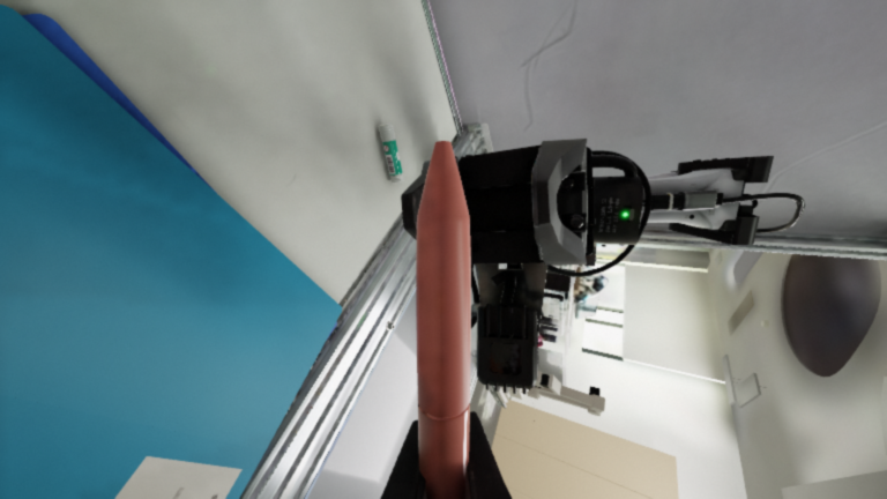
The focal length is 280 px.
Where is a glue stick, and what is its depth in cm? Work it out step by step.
Pixel: (395, 157)
Opposite edges: (389, 141), (397, 182)
Size in pixels = √((397 - 389)² + (182 - 141)²) = 42 px
Actual size ≈ 5.8 cm
Distance from the camera = focal length · actual size / size in pixels = 280 · 5.8 / 42 = 38.7 cm
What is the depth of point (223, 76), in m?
0.24
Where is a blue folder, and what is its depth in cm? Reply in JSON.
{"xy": [94, 71], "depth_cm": 17.5}
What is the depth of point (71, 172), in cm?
16.3
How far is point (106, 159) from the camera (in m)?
0.17
